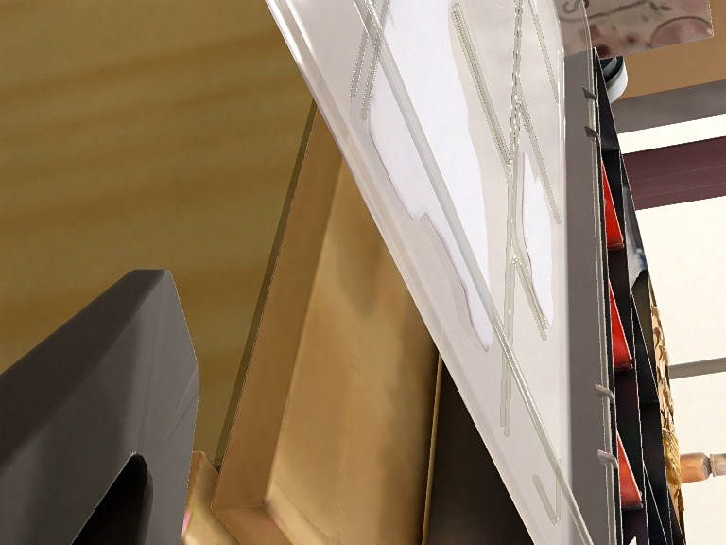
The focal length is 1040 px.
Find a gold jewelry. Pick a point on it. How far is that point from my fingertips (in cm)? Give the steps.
Where the fingertips would meet: pixel (507, 306), depth ~ 8.9 cm
Gold jewelry: pixel (668, 447), depth ~ 40.1 cm
Ahead = object depth - fingertip depth = 40.1 - 8.9 = 31.2 cm
Right of the fingertips ~ 6.9 cm
Down from the fingertips ~ 6.4 cm
Distance = sqrt(ahead**2 + right**2 + down**2) = sqrt(31.2**2 + 6.9**2 + 6.4**2) = 32.6 cm
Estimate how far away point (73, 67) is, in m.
0.323
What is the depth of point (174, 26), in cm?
32.4
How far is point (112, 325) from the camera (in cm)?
7.3
